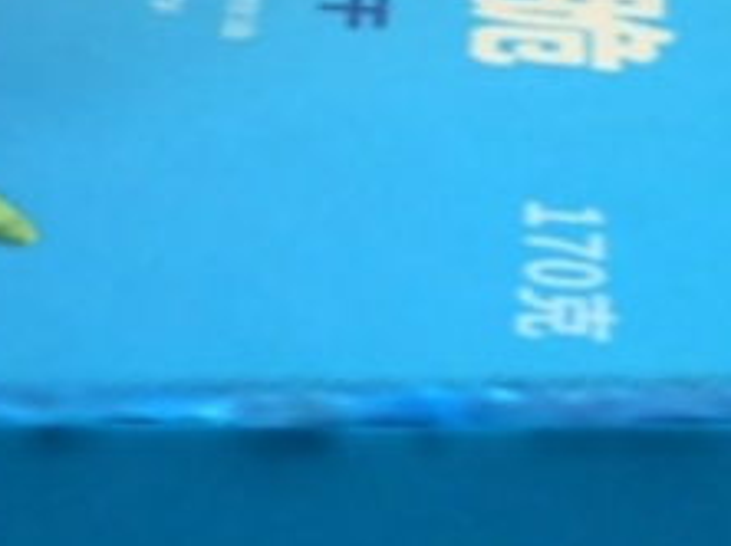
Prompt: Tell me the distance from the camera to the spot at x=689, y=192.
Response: 42 cm

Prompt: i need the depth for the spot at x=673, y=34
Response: 45 cm

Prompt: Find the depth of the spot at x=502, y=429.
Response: 38 cm

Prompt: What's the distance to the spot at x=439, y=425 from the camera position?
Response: 38 cm

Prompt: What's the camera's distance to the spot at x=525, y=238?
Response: 41 cm

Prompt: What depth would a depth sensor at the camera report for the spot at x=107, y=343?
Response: 39 cm

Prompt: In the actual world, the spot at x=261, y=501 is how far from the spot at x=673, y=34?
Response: 8 cm

